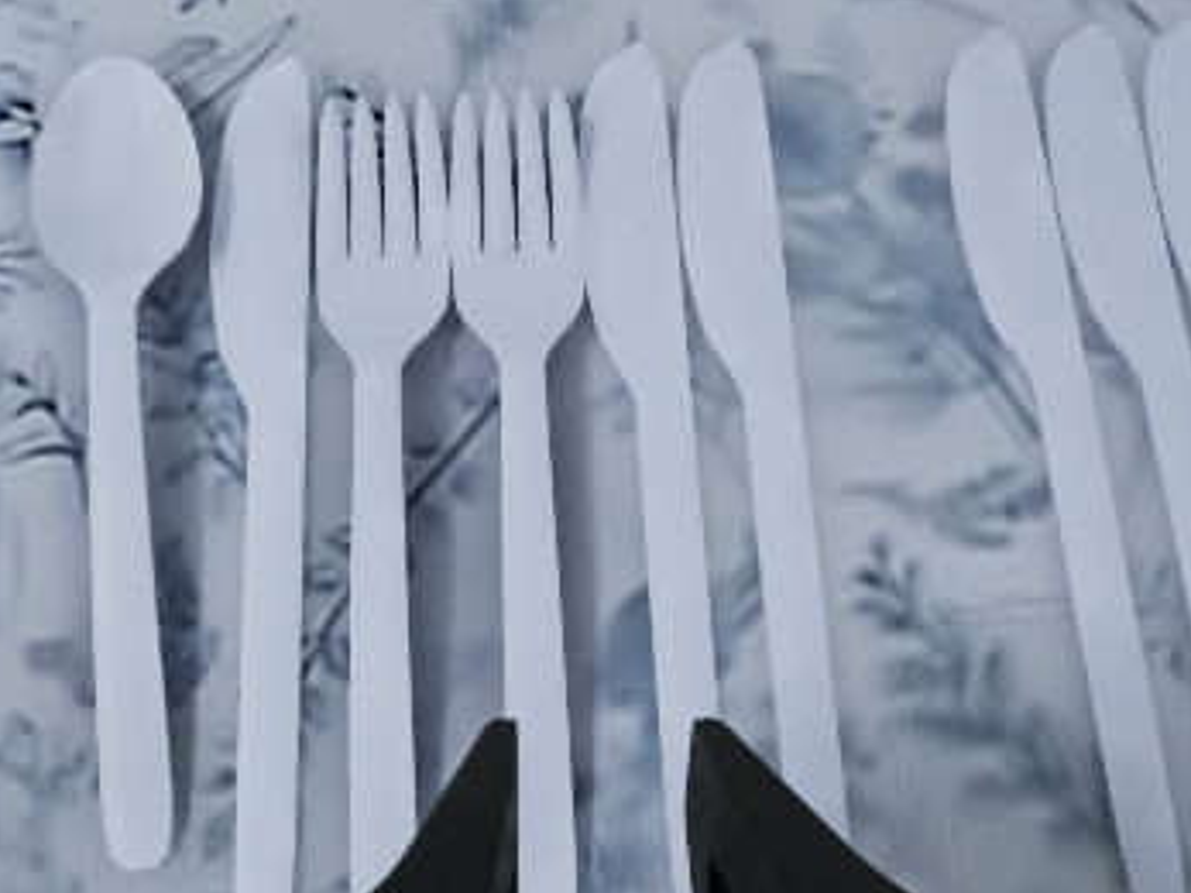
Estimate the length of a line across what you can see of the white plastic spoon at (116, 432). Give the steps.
Actual size ≈ 15.3 cm
Endpoints: (116, 54), (116, 862)
Size in pixels = 862 - 54 = 808 px
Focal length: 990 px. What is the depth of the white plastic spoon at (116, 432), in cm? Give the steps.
Distance from the camera = focal length * actual size / size in pixels = 990 * 15.3 / 808 = 18.7 cm
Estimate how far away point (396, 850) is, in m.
0.16
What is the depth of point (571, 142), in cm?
19.4
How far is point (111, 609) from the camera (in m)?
0.17
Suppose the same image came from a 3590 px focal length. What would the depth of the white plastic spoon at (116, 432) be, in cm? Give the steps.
Distance from the camera = focal length * actual size / size in pixels = 3590 * 15.3 / 808 = 68.0 cm
